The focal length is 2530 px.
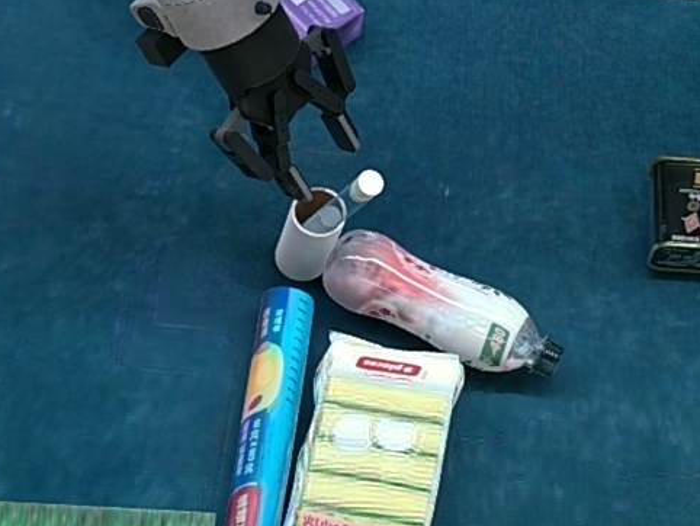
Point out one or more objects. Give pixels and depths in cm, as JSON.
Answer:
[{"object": "drink bottle", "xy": [491, 326], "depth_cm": 211.3}, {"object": "clear tube", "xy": [342, 199], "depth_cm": 204.5}]

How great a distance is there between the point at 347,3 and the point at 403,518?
503 mm

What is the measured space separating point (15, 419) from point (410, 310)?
342mm

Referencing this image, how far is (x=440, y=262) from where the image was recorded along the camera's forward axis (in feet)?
7.247

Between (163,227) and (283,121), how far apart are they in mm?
243

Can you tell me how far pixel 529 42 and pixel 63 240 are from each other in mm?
470

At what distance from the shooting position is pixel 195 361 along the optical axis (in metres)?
2.147

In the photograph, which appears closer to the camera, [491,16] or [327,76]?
[327,76]

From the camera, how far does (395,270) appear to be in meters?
2.131

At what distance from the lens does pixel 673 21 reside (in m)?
2.342

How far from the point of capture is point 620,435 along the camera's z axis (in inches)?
84.61

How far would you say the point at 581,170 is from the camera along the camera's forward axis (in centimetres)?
226.2

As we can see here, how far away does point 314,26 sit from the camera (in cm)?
203.4

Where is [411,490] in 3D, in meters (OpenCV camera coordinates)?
(0.050, 0.183, 2.035)

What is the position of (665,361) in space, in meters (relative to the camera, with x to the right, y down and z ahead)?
(0.273, 0.085, 2.184)

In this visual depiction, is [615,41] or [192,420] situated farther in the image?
[615,41]

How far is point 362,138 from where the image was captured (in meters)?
2.258
